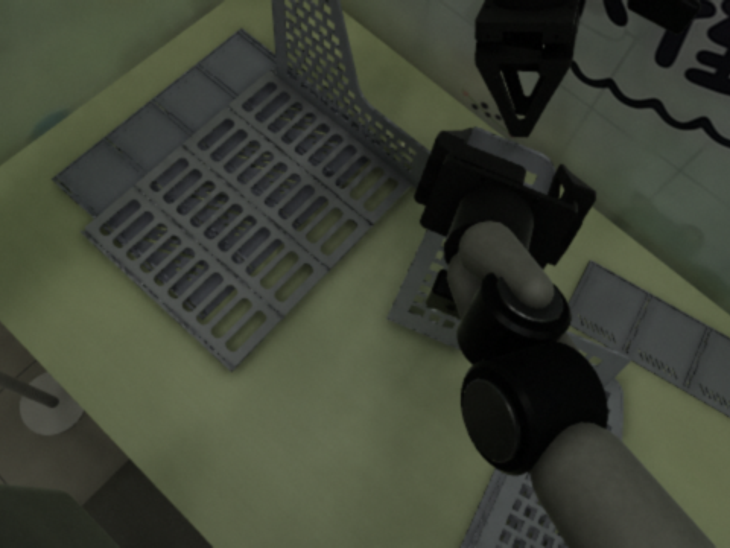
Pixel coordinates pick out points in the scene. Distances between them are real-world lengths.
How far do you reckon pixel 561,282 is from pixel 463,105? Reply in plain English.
Around 27.2 cm, point to point.
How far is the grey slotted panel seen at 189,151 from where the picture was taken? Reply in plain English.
Looks like 80.0 cm.
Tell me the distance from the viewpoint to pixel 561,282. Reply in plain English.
78.8 cm or so.
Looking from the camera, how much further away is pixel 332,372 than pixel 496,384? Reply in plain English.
Pixel 332,372 is farther by 38.2 cm.
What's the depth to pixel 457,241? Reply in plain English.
44.6 cm from the camera.
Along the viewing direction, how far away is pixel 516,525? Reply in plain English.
It's about 68.5 cm away.
